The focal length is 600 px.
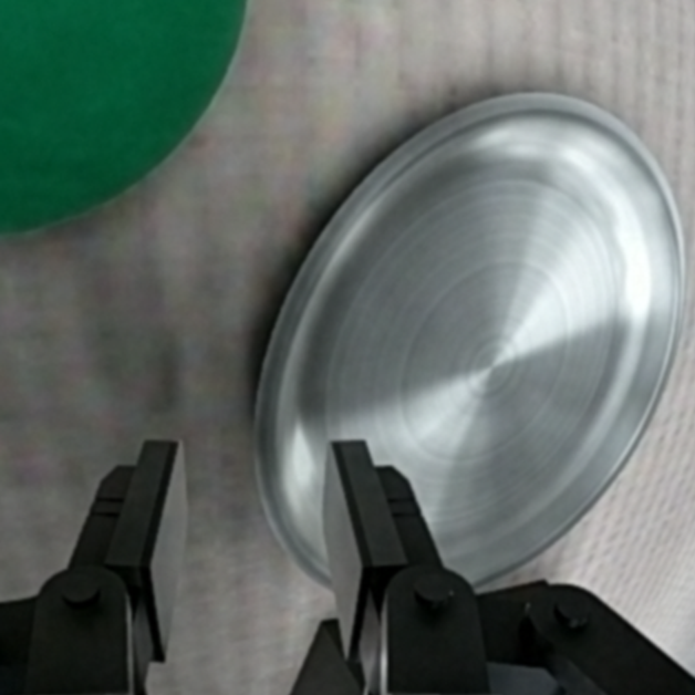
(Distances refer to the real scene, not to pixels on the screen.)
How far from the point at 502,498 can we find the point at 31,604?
0.488 feet

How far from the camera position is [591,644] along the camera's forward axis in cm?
6.6

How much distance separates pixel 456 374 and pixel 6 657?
0.12 meters

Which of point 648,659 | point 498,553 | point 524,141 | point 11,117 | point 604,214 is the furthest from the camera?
point 498,553

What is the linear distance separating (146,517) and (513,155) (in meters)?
0.11

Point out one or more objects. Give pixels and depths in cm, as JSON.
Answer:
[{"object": "metal plate", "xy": [528, 349], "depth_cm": 16.5}]

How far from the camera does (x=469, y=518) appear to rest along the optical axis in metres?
0.18

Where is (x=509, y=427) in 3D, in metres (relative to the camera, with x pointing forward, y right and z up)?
(0.174, 0.048, -0.023)

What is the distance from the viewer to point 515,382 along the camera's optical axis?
167 mm

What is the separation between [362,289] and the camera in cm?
13.3

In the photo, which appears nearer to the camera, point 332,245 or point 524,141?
point 332,245

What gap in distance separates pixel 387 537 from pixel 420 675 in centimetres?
2.6

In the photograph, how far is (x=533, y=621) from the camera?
70mm

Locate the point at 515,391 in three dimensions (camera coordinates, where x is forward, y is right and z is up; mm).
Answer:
(169, 48, -12)

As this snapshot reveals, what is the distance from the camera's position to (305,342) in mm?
126

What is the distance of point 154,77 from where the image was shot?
0.166 ft

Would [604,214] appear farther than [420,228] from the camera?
Yes

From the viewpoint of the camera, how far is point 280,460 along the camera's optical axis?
0.414 ft
